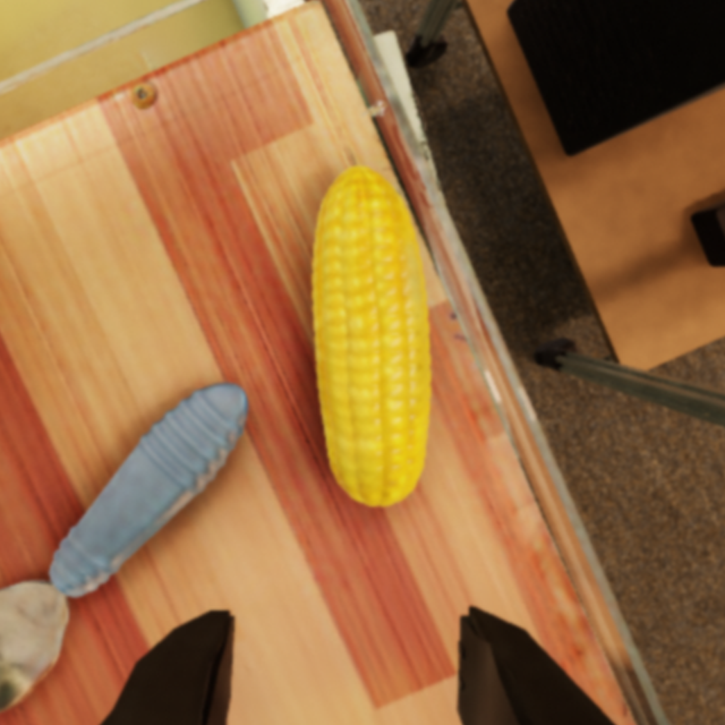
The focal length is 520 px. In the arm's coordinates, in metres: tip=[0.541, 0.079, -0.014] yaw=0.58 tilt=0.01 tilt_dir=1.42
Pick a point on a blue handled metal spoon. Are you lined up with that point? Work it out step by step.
Blue handled metal spoon: pixel (204, 435)
Spot straight below the gripper: (325, 515)
Offset right in the image ~ -0.037 m
Offset up in the image ~ 0.030 m
Image right, in the arm's axes = (cos(yaw), sin(yaw)) = (cos(0.58), sin(0.58)) = (0.836, 0.548)
Image up, in the arm's axes = (-sin(yaw), cos(yaw)) = (-0.548, 0.836)
Move = offset right * image right + offset up * image up = -0.037 * (0.836, 0.548) + 0.030 * (-0.548, 0.836) = (-0.047, 0.005) m
New position = tip + move = (0.541, 0.079) + (-0.047, 0.005) = (0.494, 0.084) m
Length of the move = sqrt((-0.047)**2 + 0.005**2) = 0.047 m
Lined up (within 0.02 m)? 0.047 >= 0.02, so no
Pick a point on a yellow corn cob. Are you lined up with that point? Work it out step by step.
Yellow corn cob: pixel (371, 434)
Spot straight below the gripper: (325, 515)
Offset right in the image ~ 0.010 m
Offset up in the image ~ 0.035 m
Image right, in the arm's axes = (cos(yaw), sin(yaw)) = (cos(0.58), sin(0.58)) = (0.836, 0.548)
Image up, in the arm's axes = (-sin(yaw), cos(yaw)) = (-0.548, 0.836)
Move = offset right * image right + offset up * image up = 0.010 * (0.836, 0.548) + 0.035 * (-0.548, 0.836) = (-0.011, 0.035) m
New position = tip + move = (0.541, 0.079) + (-0.011, 0.035) = (0.530, 0.114) m
Length of the move = sqrt((-0.011)**2 + 0.035**2) = 0.037 m
Lined up (within 0.02 m)? 0.037 >= 0.02, so no
